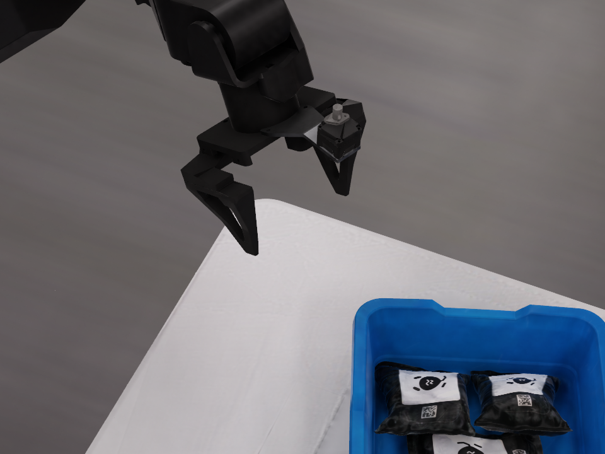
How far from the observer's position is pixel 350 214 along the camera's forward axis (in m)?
2.938

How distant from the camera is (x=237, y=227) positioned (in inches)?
59.94

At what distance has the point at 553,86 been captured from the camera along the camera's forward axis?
3160 mm

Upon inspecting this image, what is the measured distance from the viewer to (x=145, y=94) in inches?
122.09

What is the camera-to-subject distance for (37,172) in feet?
9.744

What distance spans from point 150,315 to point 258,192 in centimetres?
30.1

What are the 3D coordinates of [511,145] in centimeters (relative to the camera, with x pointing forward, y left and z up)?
(305.9, -34.0, 13.3)

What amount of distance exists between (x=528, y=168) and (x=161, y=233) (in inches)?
23.79

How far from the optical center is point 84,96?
3.093 metres

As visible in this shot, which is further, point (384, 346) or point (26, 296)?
point (26, 296)

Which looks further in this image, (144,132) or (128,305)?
(144,132)

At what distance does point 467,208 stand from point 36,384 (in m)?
0.740

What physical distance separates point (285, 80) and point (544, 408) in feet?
1.370

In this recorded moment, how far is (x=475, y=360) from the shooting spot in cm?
177.5

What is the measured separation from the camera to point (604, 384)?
1.688 m

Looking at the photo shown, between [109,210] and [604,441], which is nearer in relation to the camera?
[604,441]

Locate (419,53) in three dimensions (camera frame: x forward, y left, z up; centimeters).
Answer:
(320.0, -19.9, 29.5)
